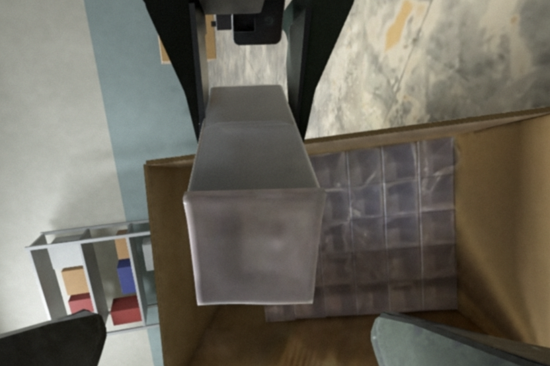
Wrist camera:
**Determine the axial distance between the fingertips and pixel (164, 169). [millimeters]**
283 mm

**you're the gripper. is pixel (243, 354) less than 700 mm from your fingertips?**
yes

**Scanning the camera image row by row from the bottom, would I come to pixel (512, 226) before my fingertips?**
no

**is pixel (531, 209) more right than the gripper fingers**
yes

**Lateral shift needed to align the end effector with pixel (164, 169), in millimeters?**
left 82 mm

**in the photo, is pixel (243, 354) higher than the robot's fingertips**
no

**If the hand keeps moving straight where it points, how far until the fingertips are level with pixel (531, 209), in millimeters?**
209 mm

